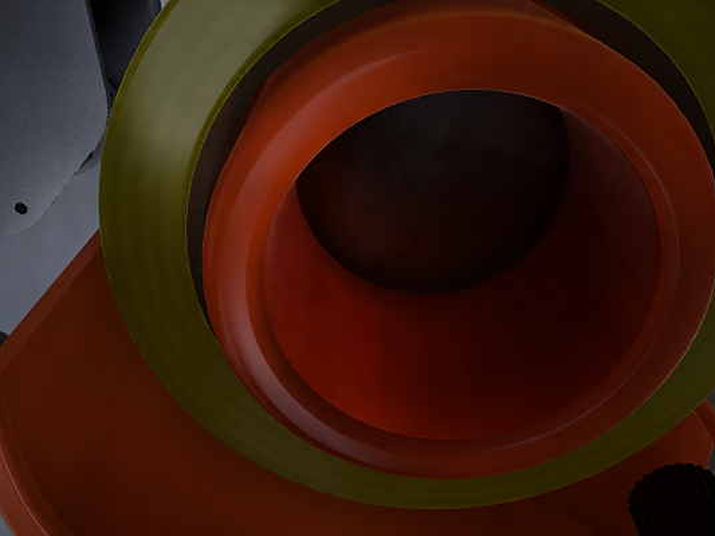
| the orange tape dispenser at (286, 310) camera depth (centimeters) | 10.7 |
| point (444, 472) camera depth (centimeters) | 10.7 |
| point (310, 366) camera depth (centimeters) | 10.6 |
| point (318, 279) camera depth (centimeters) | 13.0 |
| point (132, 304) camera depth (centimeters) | 10.6 |
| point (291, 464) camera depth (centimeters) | 12.1 |
